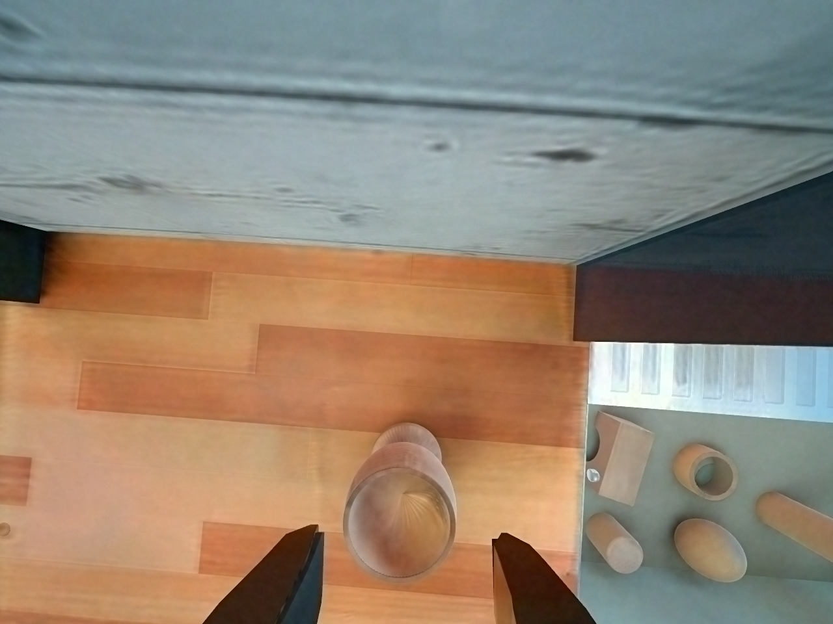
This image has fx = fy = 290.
In terms of depth, which comes first from the camera: the short wooden cylinder at [608, 542] or the wooden goblet cup at [385, 530]?
[1] the short wooden cylinder
[2] the wooden goblet cup

[2]

i wonder if the wooden goblet cup at [385, 530] is wider than 9 cm
[1] No
[2] Yes

[1]

If you stretched a string from the tall wooden cylinder at [805, 524] straight to the short wooden cylinder at [608, 542], how long would it be?
[1] 15 cm
[2] 68 cm
[3] 32 cm

[1]

